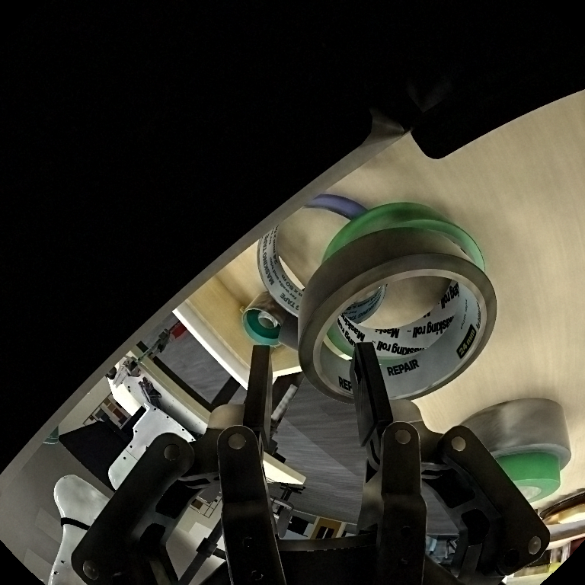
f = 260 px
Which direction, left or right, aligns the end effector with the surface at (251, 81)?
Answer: left
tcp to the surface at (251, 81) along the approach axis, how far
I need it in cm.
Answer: 5.7
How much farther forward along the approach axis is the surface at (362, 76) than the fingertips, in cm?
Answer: 1.3
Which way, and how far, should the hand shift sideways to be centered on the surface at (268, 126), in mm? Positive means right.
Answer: -17
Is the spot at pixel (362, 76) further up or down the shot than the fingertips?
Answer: Up.
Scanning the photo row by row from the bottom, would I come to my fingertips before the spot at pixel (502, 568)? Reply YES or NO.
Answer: NO.
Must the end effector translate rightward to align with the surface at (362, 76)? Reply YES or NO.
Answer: YES.
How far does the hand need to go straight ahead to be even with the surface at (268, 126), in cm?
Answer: 2.7
